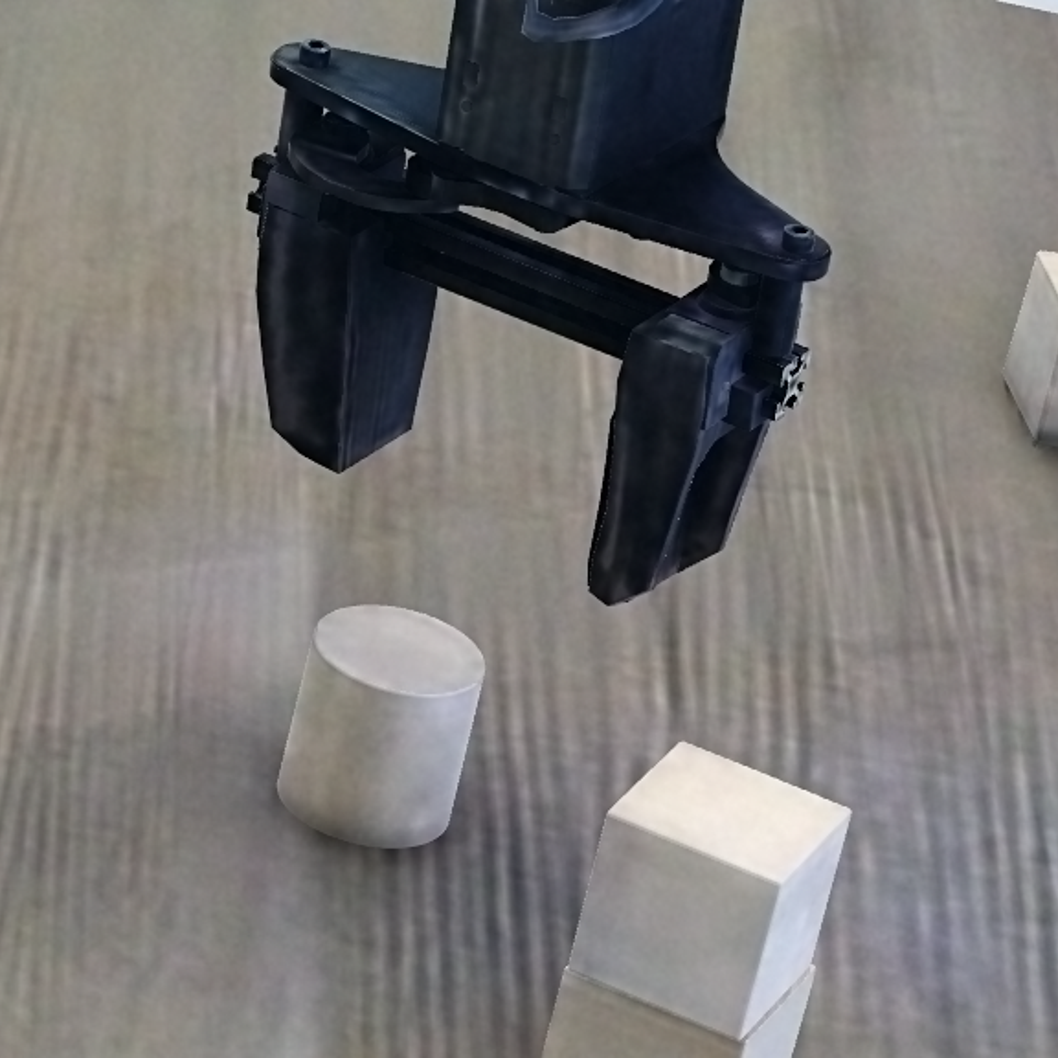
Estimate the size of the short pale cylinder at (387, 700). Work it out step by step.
Physical size ≈ 4.0 cm
Endpoints: (353, 843), (409, 610)
Size in the image = √((409 − 353)² + (843 − 610)²) = 240 px
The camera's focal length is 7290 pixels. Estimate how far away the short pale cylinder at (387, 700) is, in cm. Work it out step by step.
Distance from the camera = focal length × physical size ÷ size in the image = 7290 × 4.0 ÷ 240 = 121.5 cm
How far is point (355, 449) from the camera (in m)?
1.19
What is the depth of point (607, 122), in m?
1.15
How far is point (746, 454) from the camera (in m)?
1.17
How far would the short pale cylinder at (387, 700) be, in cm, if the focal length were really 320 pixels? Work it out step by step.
Distance from the camera = focal length × physical size ÷ size in the image = 320 × 4.0 ÷ 240 = 5.3 cm
